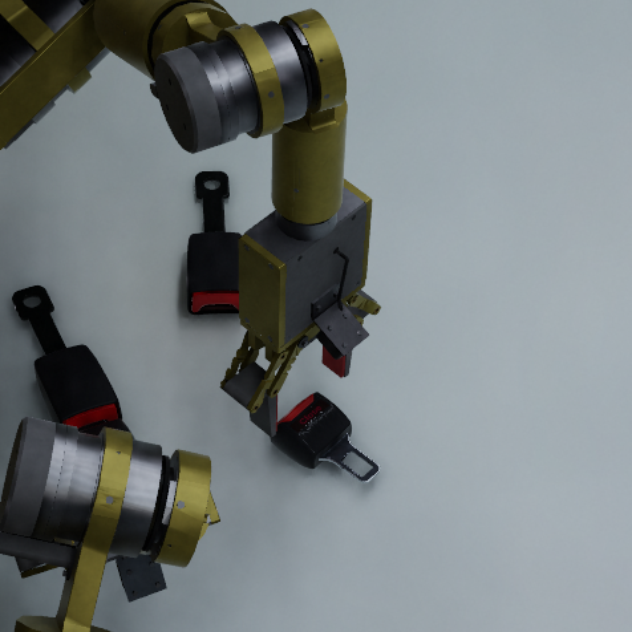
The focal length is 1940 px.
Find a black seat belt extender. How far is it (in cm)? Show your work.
Pixel: (321, 440)
Edges: (290, 410), (362, 483)
Apparent size = √((362 - 290)² + (483 - 410)²) = 103 px
Real size ≈ 8.2 cm
Depth = focal length × real size / apparent size = 1940 × 8.2 / 103 = 154.4 cm
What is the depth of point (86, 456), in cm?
102.1
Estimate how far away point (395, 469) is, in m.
1.524
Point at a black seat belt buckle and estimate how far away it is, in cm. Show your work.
Pixel: (72, 368)
Edges: (34, 368), (87, 347)
Apparent size = √((87 - 34)² + (368 - 347)²) = 57 px
Real size ≈ 4.5 cm
Depth = focal length × real size / apparent size = 1940 × 4.5 / 57 = 153.2 cm
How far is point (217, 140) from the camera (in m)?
1.175
